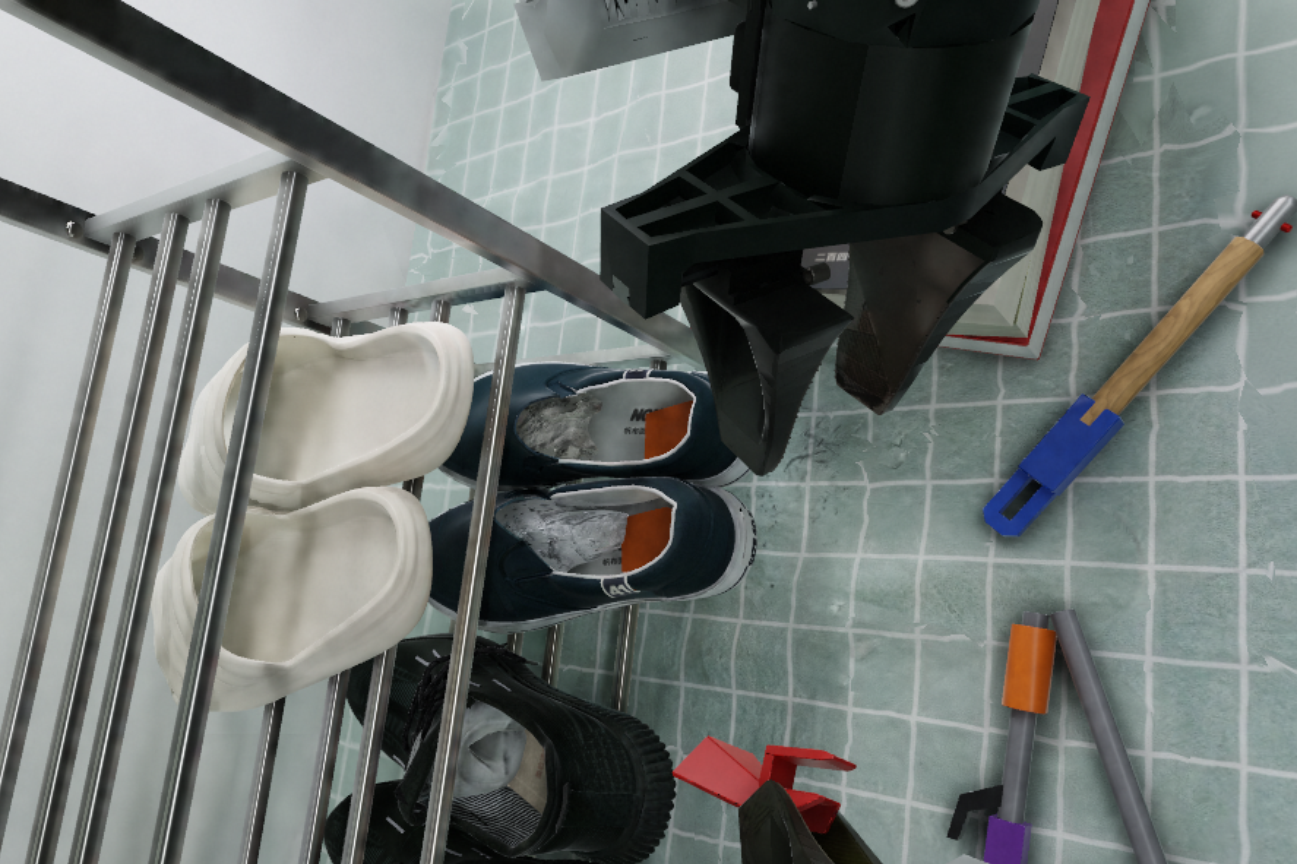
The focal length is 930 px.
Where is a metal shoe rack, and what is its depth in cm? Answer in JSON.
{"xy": [281, 173], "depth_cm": 40.4}
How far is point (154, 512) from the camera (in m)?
0.414
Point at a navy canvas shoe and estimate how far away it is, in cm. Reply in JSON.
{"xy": [546, 559], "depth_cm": 59.2}
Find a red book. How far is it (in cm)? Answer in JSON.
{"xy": [1107, 37], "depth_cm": 52.5}
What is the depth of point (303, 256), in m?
0.843
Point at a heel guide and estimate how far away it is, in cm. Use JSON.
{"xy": [731, 771], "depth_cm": 39.9}
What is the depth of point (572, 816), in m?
0.499
